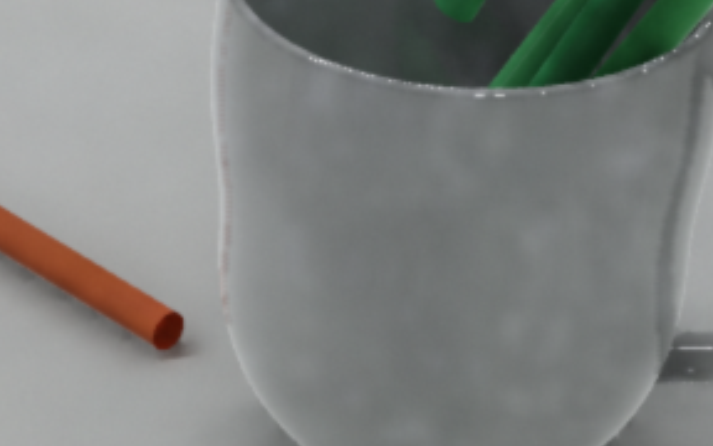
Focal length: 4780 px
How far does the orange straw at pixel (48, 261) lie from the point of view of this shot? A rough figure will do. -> 95 cm.
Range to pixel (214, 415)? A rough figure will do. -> 91 cm.
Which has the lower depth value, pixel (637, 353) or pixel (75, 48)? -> Pixel (637, 353).
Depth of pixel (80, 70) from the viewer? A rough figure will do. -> 103 cm.
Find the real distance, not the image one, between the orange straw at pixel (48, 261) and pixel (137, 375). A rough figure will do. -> 4 cm.
